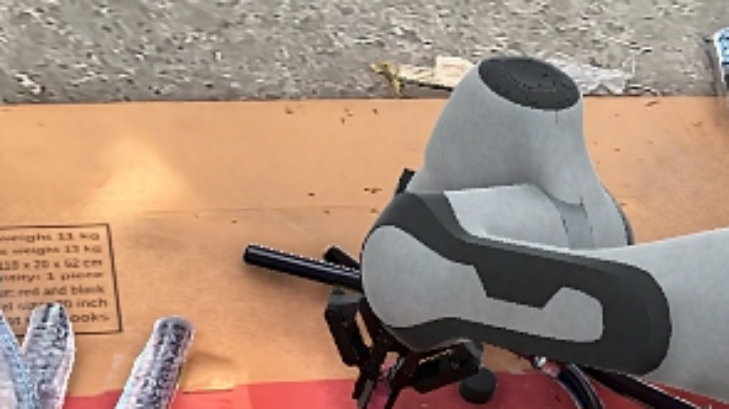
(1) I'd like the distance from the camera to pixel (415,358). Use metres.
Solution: ~1.30m
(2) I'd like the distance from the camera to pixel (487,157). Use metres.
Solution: ~1.13m
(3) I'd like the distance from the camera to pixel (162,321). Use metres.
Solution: ~1.64m
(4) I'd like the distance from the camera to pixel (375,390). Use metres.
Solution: ~1.34m
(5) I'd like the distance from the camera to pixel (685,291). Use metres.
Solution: ~0.91m
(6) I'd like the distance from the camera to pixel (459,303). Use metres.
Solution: ~1.02m
